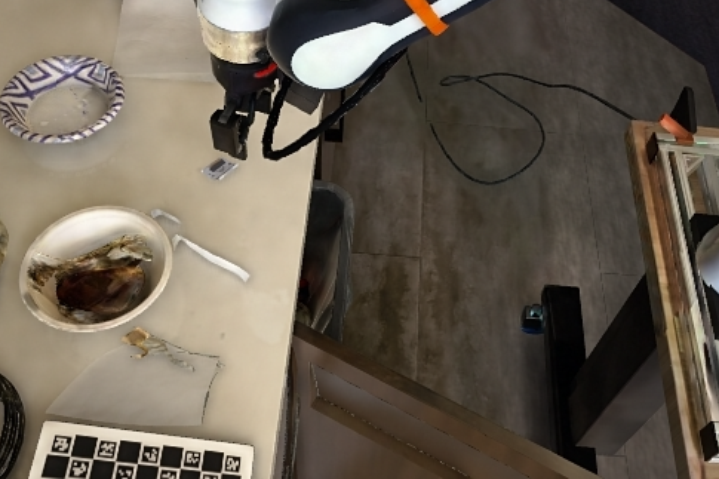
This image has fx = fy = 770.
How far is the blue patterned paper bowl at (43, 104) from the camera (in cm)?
94.4
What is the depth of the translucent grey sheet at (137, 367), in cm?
81.9
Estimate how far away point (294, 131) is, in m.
1.045
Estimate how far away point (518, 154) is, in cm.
219.5
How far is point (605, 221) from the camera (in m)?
2.082
